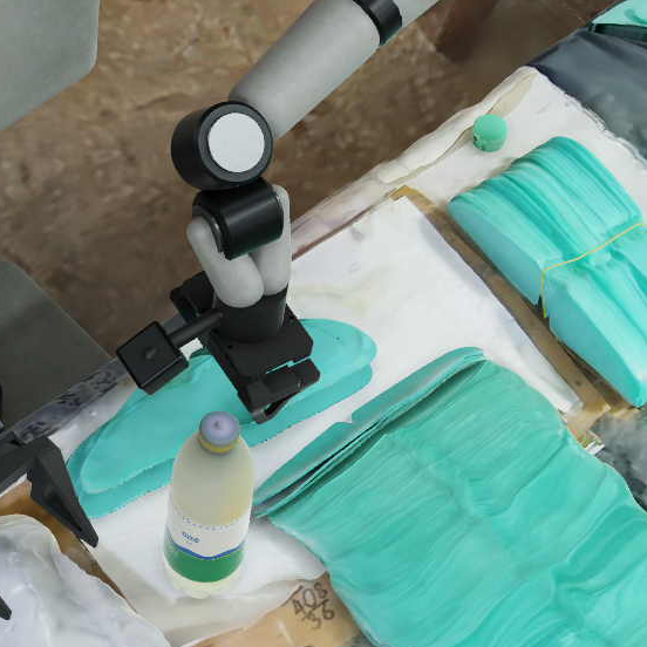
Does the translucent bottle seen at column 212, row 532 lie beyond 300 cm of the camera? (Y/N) N.
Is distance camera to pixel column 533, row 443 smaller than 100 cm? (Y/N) N.
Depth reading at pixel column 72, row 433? ~234 cm.
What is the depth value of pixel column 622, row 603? ~226 cm.
